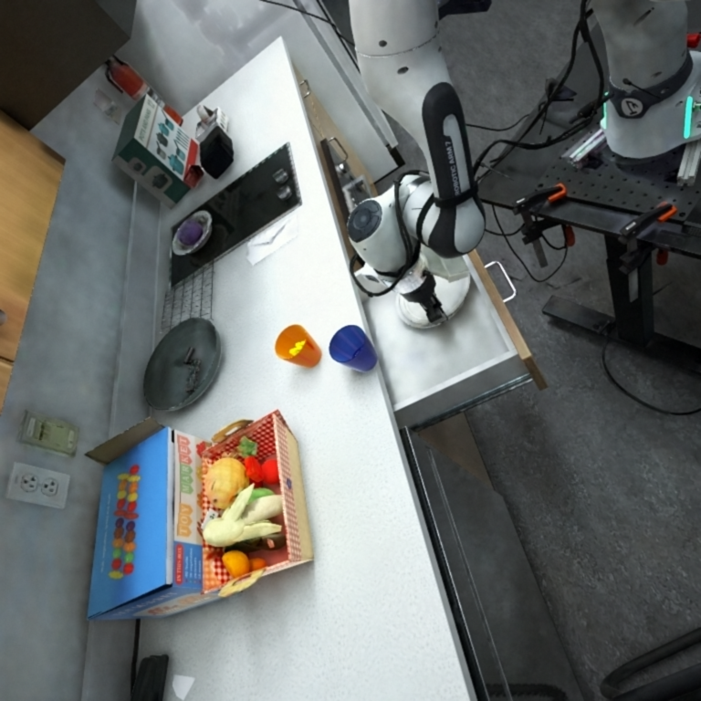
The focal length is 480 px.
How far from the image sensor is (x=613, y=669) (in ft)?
4.032

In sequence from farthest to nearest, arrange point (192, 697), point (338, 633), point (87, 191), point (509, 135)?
point (509, 135), point (87, 191), point (192, 697), point (338, 633)

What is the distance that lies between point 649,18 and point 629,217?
1.062 feet

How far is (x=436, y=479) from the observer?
951mm

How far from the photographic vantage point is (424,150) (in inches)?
25.74

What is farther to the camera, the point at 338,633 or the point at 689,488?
the point at 689,488

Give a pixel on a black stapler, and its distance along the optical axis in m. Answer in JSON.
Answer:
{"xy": [149, 685], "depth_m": 0.843}

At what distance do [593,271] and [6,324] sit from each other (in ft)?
5.697

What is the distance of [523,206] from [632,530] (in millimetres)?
969

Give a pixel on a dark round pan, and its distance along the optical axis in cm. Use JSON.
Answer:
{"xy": [174, 345], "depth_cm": 129.5}

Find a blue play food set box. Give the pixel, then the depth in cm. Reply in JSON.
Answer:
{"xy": [162, 560], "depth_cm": 76.0}

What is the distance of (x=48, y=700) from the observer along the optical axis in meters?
0.779

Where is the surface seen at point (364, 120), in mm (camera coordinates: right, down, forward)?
(67, -1084, 2253)

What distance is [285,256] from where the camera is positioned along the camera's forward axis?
1227 mm

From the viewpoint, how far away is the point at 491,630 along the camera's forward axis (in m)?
0.801

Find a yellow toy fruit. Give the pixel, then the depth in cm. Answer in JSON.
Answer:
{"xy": [233, 474], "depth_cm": 85.1}

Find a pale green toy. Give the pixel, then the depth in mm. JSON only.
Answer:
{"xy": [253, 520], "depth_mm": 814}

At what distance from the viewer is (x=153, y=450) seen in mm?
889

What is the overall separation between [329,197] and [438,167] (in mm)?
649

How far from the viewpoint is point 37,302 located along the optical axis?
111.2 cm

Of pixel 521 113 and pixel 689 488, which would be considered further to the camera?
pixel 521 113

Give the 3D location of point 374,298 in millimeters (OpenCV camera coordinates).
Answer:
(62, -135, 1227)
